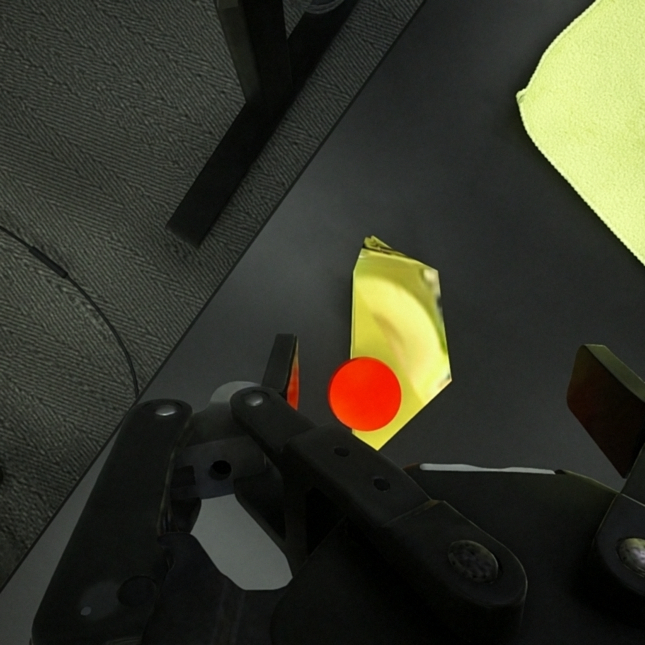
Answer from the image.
Give me the depth of the point at (251, 326). About 304 mm
between the emergency stop box at (406, 317) and the point at (457, 371) which is further from camera The point at (457, 371)
depth from camera for the point at (57, 644) About 63 mm
